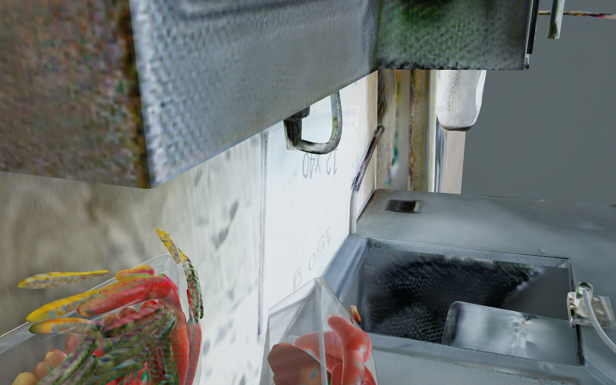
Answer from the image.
### How far does the cable connector at pixel (x=296, y=130) sit from the spot at (x=385, y=265)? Round it.
About 0.35 meters.

### What's the range from the camera to the spot at (x=80, y=6)? Round it.
About 0.12 meters.

### I need the actual distance from the spot at (x=273, y=284) to the spot at (x=605, y=327), not the on-screen one. Round it.
About 0.26 meters.

